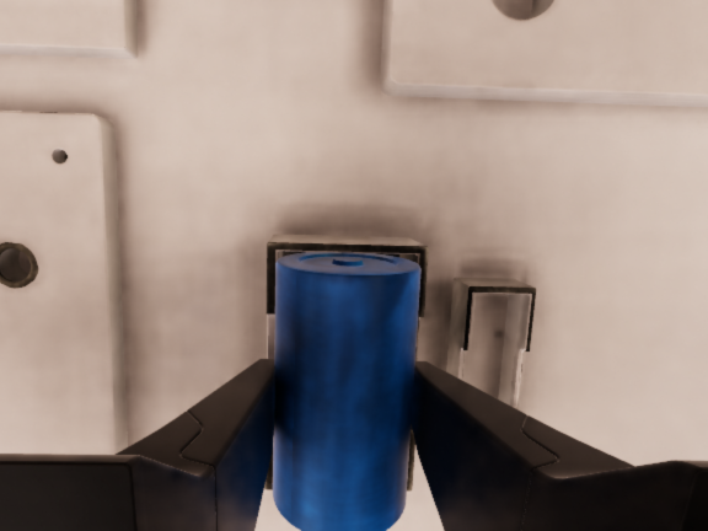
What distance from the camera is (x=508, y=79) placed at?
4.55 inches

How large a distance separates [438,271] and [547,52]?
0.061 meters

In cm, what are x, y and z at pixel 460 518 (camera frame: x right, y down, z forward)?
(1.9, 4.5, 8.3)

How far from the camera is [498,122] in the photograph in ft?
0.428

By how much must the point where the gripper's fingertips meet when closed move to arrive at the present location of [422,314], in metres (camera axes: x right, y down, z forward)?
(0.022, -0.016, 0.003)

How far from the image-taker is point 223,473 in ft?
0.204

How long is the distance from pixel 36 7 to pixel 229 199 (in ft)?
0.211

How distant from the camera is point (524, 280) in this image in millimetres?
139

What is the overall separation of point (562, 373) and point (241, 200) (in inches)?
4.28

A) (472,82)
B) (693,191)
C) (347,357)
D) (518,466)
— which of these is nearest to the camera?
(518,466)

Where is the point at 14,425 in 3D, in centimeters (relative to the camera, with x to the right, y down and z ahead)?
(-9.5, 4.5, 12.1)

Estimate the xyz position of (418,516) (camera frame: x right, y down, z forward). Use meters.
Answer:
(0.020, 0.080, 0.148)

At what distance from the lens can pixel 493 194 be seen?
134mm

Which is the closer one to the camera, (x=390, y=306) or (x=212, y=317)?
(x=390, y=306)

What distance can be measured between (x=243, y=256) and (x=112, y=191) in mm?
39

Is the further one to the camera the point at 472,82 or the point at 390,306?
the point at 472,82

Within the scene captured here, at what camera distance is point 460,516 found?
8.3 centimetres

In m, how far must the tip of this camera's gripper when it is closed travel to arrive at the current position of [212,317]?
0.043

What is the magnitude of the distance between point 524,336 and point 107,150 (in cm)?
12.2

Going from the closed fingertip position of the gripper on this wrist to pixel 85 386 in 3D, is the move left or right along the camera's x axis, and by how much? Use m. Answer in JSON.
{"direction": "left", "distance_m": 0.069}

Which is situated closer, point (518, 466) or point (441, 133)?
point (518, 466)

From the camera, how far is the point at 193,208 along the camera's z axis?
0.411ft

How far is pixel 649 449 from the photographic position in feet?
0.500

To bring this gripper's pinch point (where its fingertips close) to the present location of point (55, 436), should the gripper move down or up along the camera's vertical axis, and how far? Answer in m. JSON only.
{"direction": "down", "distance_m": 0.020}

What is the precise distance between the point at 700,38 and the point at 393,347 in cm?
10.8

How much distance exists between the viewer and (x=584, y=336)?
144mm

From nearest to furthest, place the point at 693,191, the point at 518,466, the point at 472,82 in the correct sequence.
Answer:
the point at 518,466, the point at 472,82, the point at 693,191
